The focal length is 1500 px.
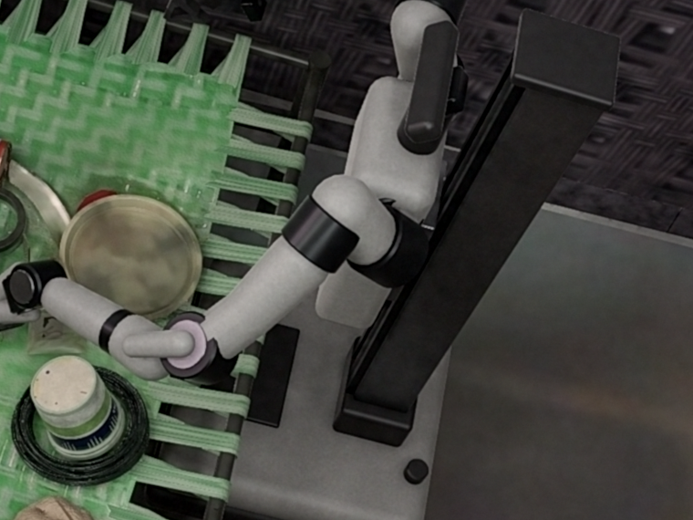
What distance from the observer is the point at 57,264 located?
208.6 centimetres

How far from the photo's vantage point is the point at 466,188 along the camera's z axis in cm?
201.0

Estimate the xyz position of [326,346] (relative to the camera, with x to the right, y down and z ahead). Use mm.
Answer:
(-35, 156, 2718)

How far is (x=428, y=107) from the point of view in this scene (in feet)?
6.071

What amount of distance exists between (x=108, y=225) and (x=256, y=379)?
1.393 feet

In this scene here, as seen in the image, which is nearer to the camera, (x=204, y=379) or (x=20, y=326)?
(x=204, y=379)

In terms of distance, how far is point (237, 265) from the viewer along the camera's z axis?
108.54 inches

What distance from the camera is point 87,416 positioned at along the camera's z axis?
212.5 cm

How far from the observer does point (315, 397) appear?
266.3 centimetres

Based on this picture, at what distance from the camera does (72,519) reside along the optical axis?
6.919 ft

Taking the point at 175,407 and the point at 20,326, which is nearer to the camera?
the point at 20,326

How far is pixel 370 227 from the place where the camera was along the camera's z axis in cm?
187.3

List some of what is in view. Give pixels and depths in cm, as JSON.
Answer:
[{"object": "black wire coil", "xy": [121, 454], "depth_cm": 219.8}, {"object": "curved silvery-grey strip", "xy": [34, 186], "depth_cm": 242.1}]

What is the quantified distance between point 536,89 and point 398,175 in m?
0.253

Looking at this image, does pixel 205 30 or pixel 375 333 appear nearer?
pixel 375 333

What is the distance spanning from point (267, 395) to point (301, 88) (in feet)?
1.796

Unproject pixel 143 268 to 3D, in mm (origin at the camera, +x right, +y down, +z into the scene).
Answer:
(-320, 14, 2381)

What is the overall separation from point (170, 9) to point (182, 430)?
0.658m
